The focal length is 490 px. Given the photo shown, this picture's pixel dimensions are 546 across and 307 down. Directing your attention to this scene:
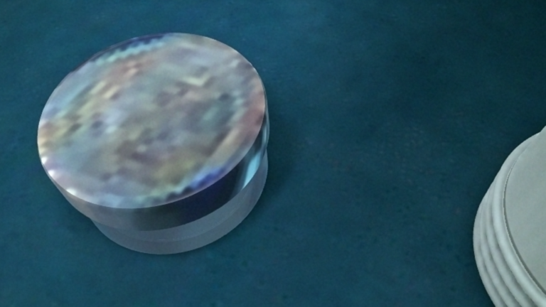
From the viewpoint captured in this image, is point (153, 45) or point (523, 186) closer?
point (523, 186)

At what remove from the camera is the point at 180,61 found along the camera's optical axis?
0.150m

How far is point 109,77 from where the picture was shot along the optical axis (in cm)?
14.8

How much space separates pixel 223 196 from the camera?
13.0cm

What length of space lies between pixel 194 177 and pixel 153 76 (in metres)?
0.040

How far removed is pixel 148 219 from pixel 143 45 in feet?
0.201

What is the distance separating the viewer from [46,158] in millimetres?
131

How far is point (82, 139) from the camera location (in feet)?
0.442

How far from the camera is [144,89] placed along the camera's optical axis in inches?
5.69

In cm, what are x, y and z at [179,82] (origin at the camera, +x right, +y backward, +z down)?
(-2.8, -14.5, -2.1)

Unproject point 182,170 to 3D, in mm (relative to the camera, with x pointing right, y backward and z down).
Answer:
(-24, -127, 5)

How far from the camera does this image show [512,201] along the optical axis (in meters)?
0.124

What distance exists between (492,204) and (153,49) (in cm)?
11.0

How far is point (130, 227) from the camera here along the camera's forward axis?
0.421 ft

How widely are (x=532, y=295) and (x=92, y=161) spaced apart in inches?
4.55

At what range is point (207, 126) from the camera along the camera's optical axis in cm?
13.5

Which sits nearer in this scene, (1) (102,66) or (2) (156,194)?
(2) (156,194)

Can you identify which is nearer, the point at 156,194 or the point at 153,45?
the point at 156,194

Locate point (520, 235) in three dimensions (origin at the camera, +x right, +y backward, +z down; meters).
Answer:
(0.061, -0.119, 0.020)

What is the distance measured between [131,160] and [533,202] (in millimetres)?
100
